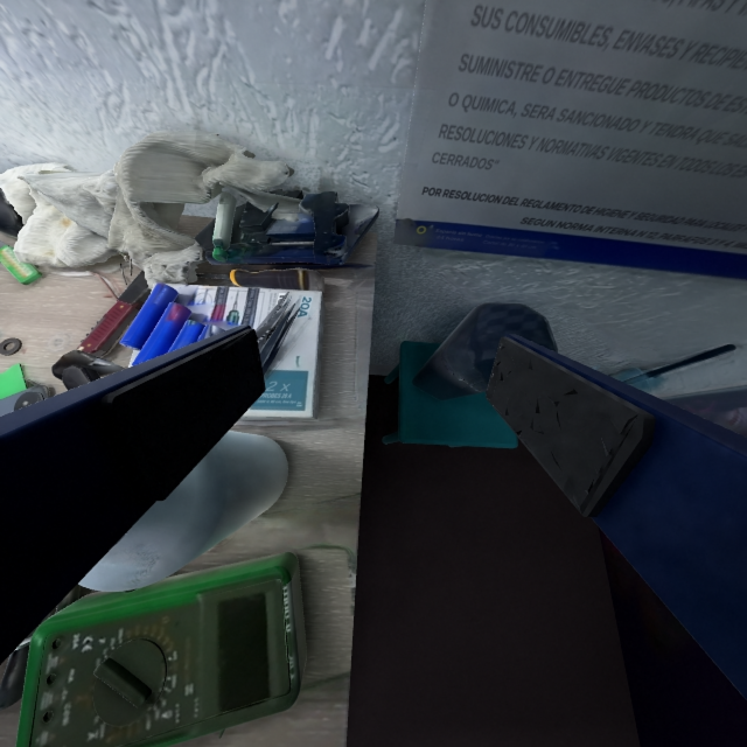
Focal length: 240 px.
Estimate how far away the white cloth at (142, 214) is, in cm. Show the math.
Actual size: about 29.3 cm
Edges: (14, 248), (287, 178)
Apparent size = sqrt((287 - 14)^2 + (248 - 178)^2) = 282 px
Distance from the camera = focal length * actual size / apparent size = 240 * 29.3 / 282 = 24.9 cm
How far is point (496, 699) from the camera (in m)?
0.757
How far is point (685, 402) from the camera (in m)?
0.695
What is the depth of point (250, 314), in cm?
24.0
